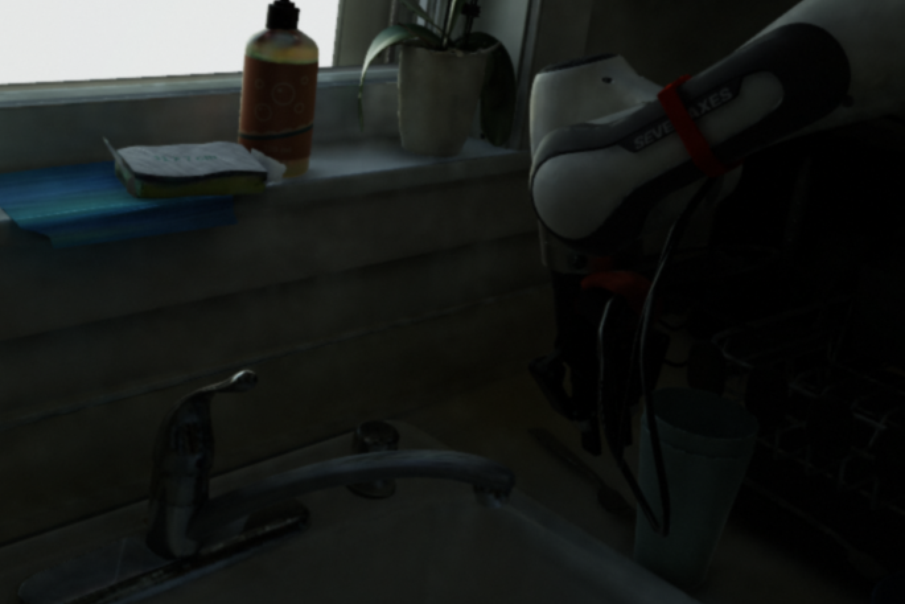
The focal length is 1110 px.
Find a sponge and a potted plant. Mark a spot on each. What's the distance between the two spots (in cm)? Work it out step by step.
Sponge: pixel (147, 181), depth ≈ 86.2 cm
Potted plant: pixel (460, 68), depth ≈ 106.0 cm
Gap across the image ≈ 28.6 cm
Depth gap = 106.0 − 86.2 = 19.8 cm
Distance = √(gap across the image² + depth gap²) = √(28.6² + 19.8²) = 34.8 cm
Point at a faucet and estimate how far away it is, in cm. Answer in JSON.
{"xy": [136, 565], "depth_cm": 81.6}
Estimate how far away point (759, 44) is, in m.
0.69
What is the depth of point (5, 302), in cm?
82.0
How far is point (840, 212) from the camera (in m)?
1.28
